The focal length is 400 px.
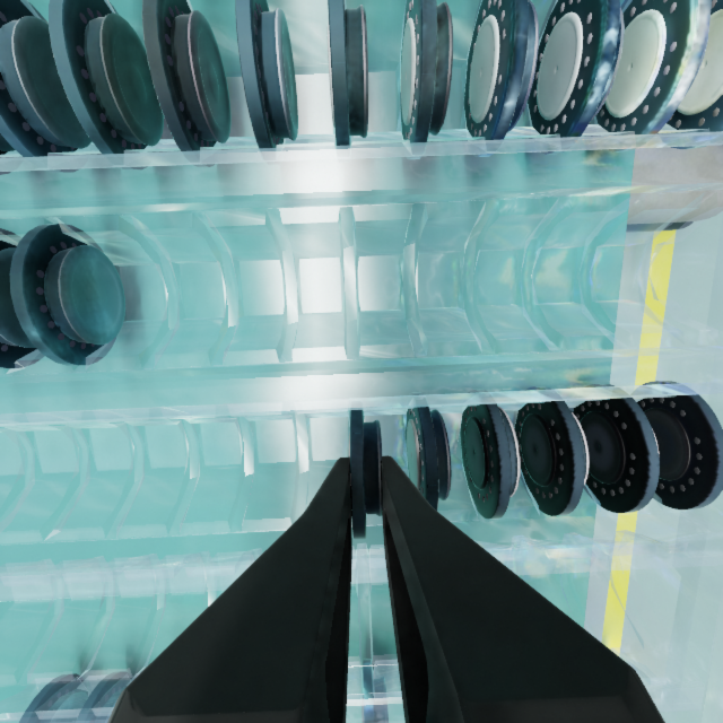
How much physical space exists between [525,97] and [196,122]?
0.082 meters

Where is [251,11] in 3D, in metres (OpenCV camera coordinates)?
(-0.024, -0.075, 0.085)

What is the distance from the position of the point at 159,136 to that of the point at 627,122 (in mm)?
131

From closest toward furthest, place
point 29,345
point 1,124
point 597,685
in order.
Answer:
point 597,685 → point 1,124 → point 29,345

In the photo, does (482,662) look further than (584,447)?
No

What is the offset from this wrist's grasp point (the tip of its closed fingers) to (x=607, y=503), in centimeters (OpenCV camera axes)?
(7.6, 1.2, 1.1)

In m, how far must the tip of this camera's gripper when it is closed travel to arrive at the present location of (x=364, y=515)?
0.015

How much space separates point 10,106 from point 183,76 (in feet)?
0.138

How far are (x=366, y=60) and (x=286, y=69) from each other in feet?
0.072

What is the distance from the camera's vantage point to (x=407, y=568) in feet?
0.221

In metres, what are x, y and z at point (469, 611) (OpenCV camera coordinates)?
(0.013, 0.031, 0.050)

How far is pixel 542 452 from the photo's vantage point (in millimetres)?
123

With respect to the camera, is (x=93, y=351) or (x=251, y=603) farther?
(x=93, y=351)

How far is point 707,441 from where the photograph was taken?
11.1 centimetres

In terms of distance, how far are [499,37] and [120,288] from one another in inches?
4.93

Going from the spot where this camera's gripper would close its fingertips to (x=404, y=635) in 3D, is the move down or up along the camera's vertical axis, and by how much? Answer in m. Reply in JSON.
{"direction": "down", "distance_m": 0.027}

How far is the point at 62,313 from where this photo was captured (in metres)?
0.103

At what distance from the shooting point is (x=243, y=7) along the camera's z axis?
0.085 m

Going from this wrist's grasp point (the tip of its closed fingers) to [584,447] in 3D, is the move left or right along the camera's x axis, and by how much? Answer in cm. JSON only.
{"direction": "right", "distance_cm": 6.3}

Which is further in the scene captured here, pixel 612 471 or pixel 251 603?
pixel 612 471

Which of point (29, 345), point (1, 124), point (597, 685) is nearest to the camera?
point (597, 685)

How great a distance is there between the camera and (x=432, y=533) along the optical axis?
6.9 cm

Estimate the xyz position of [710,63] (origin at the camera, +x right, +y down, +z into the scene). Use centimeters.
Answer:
(9.1, -7.8, 10.4)

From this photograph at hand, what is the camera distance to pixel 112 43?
0.093m

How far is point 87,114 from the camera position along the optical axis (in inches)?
3.62

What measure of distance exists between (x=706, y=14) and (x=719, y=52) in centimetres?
2.3

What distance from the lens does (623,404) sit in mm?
116
